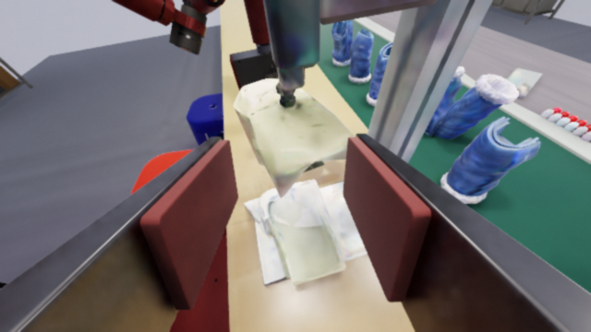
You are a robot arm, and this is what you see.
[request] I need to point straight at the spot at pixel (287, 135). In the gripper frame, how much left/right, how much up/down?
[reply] Aligning the claw with the spot at pixel (287, 135) in the gripper's frame takes 0.2 cm left and 1.0 cm down.
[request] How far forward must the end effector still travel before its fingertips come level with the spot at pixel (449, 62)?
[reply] About 11.9 cm, forward only.
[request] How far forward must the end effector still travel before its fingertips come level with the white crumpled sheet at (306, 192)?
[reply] About 23.7 cm, forward only.
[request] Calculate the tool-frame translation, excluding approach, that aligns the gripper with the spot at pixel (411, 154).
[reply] The gripper should go 14.8 cm right and 6.1 cm down.
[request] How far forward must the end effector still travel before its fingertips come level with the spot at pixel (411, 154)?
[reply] About 16.6 cm, forward only.
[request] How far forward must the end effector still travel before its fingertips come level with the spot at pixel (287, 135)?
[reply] About 7.8 cm, forward only.
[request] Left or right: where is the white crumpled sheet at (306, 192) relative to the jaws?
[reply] Hmm, right.
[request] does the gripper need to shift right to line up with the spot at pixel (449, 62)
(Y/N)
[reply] Y
